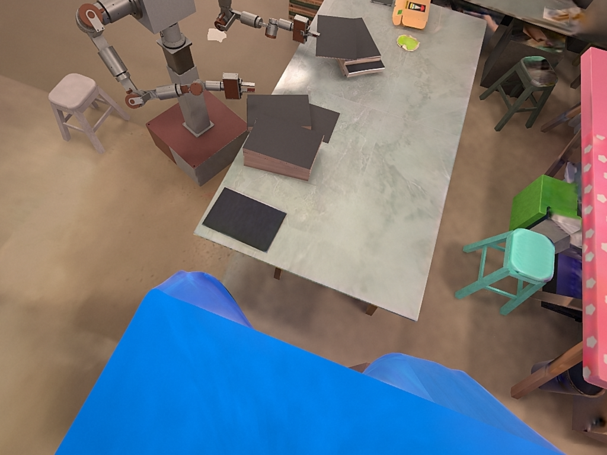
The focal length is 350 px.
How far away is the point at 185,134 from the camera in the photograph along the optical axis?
8.956 ft

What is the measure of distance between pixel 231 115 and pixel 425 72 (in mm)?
1485

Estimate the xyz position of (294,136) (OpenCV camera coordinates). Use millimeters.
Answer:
(-50, -496, 1932)

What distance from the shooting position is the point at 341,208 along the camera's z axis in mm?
1961

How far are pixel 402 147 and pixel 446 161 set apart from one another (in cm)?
27.9

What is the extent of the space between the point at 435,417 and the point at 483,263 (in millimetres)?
1754

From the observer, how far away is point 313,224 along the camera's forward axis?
190.9cm

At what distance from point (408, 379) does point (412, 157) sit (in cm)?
134.8

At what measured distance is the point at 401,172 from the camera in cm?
209.0

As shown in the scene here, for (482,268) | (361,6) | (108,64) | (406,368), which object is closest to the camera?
(406,368)

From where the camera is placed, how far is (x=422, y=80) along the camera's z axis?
2.41 metres

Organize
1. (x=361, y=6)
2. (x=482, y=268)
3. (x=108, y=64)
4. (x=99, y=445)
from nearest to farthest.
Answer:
1. (x=99, y=445)
2. (x=108, y=64)
3. (x=482, y=268)
4. (x=361, y=6)

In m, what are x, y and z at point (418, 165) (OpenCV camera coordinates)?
(0.689, -0.370, 2.118)

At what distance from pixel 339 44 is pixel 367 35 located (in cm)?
32.9

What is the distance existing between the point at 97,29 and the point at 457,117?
81.52 inches

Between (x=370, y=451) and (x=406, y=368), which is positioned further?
(x=406, y=368)

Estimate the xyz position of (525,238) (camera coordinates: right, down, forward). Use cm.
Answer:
(141.1, 7.0, 225.3)

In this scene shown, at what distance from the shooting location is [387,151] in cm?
214.3

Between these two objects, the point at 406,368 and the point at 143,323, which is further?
the point at 406,368

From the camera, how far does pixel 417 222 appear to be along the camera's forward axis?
1.96 m

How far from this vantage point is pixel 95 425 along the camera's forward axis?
3.191 feet

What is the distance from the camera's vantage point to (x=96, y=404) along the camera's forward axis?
3.259 feet
